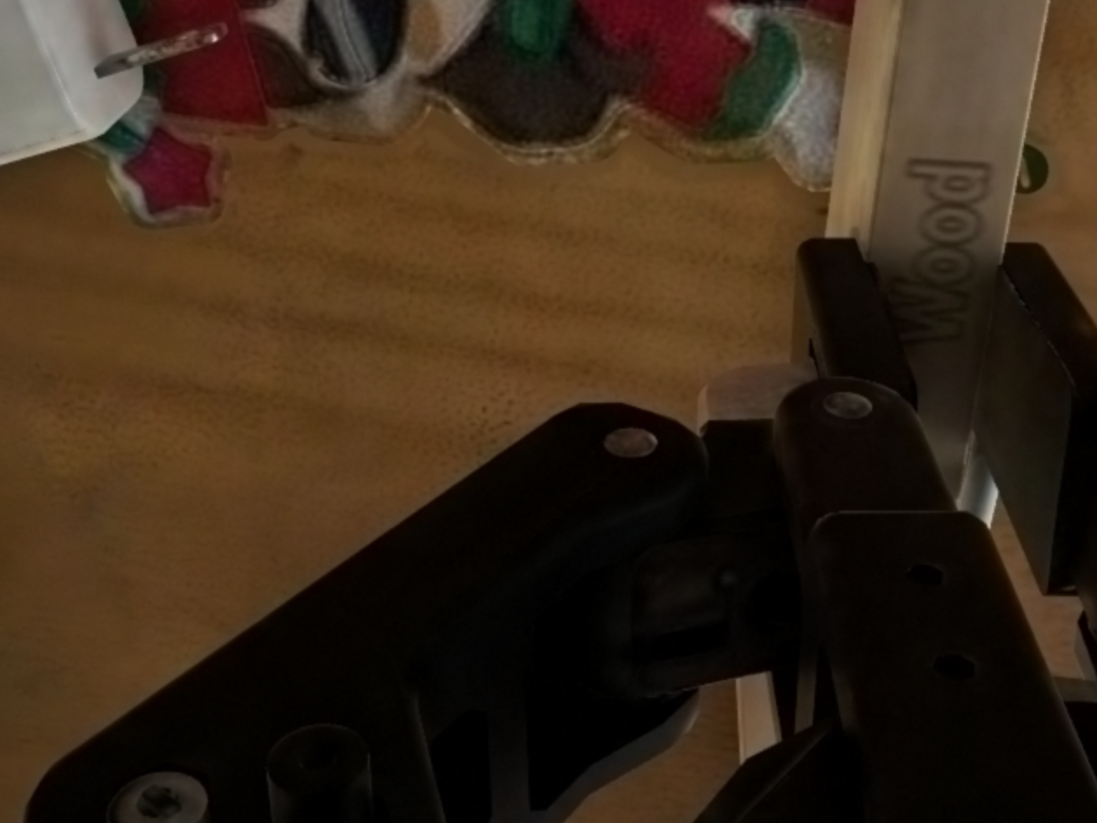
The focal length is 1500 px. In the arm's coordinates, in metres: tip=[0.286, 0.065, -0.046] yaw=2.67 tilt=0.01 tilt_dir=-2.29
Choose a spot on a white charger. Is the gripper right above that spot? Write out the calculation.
White charger: pixel (60, 47)
Going straight down, the gripper lands at: (887, 262)
Offset right in the picture ≈ -0.098 m
Offset up in the picture ≈ 0.027 m
Picture right, in the arm's axes = (cos(yaw), sin(yaw)) = (cos(2.67), sin(2.67)) = (-0.891, 0.454)
Picture up, in the arm's axes = (-sin(yaw), cos(yaw)) = (-0.454, -0.891)
Move = offset right · picture right + offset up · picture up = -0.098 · (-0.891, 0.454) + 0.027 · (-0.454, -0.891) = (0.075, -0.069) m
Target = tip + move = (0.286, 0.065) + (0.075, -0.069) = (0.361, -0.004) m
Length of the move = √(0.075² + (-0.069)²) = 0.102 m
Lined up (within 0.02 m)? 0.102 ≥ 0.02, so no
